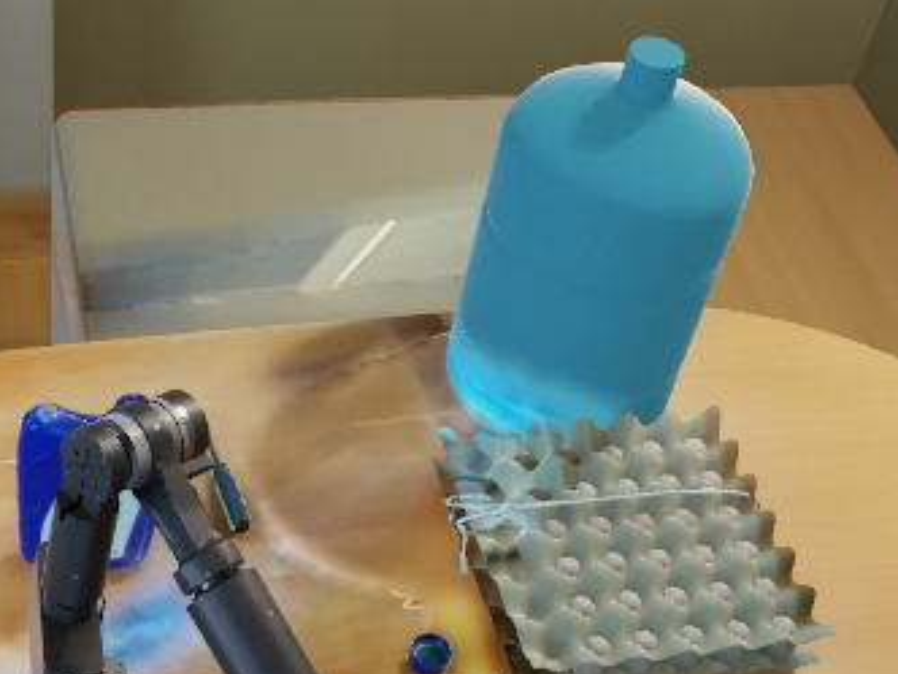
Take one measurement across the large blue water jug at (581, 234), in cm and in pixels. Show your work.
Physical size ~ 24.1 cm
Edge pixels: (482, 210), (718, 269)
Apparent size = sqrt((718 - 482)**2 + (269 - 210)**2) = 243 px
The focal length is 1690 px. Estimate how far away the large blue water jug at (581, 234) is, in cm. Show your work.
Distance from the camera = focal length * physical size / apparent size = 1690 * 24.1 / 243 = 167.6 cm
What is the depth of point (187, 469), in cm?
125.7
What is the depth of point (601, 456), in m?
1.730
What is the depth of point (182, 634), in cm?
163.9
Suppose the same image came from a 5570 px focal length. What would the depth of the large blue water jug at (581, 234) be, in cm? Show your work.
Distance from the camera = focal length * physical size / apparent size = 5570 * 24.1 / 243 = 552.4 cm
